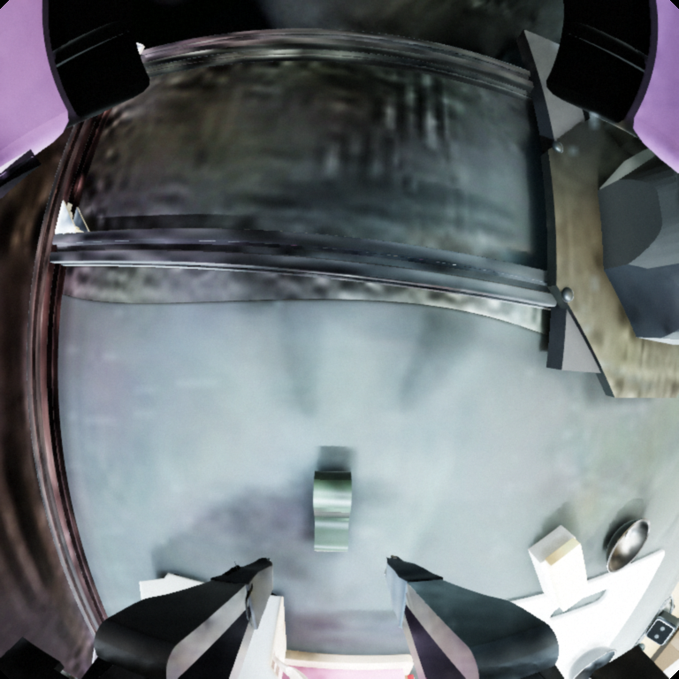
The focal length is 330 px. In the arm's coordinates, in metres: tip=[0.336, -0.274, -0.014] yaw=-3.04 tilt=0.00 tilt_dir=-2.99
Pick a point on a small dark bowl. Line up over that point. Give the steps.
Small dark bowl: pixel (631, 537)
Spot straight below the gripper: (331, 508)
Error right in the image ~ 0.280 m
Error up in the image ~ -0.099 m
Image right, in the arm's axes = (cos(yaw), sin(yaw)) = (cos(-3.04), sin(-3.04)) = (-0.995, -0.101)
Image up, in the arm's axes = (-sin(yaw), cos(yaw)) = (0.101, -0.995)
Move = error right * image right + error up * image up = 0.280 * (-0.995, -0.101) + (-0.099) * (0.101, -0.995) = (-0.289, 0.070) m
New position = tip + move = (0.336, -0.274) + (-0.289, 0.070) = (0.047, -0.204) m
Length of the move = sqrt((-0.289)**2 + 0.070**2) = 0.297 m
Already lined up (within 0.02 m)? 0.297 >= 0.02, so no
